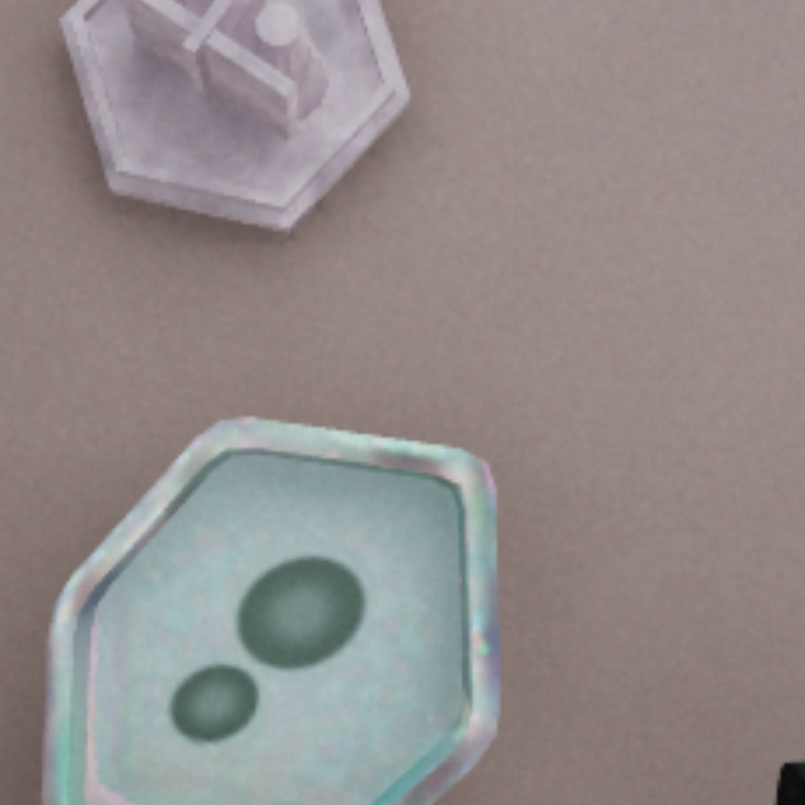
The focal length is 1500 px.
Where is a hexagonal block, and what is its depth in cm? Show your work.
Position in the image: (330, 596)
Edges: (49, 633), (500, 701)
Size in pixels = sqrt((500 - 49)^2 + (701 - 633)^2) = 456 px
Physical size: about 4.0 cm
Depth = focal length * physical size / size in pixels = 1500 * 4.0 / 456 = 13.2 cm
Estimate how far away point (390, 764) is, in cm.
13.5
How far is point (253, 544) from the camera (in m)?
0.138
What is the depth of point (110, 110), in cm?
18.4
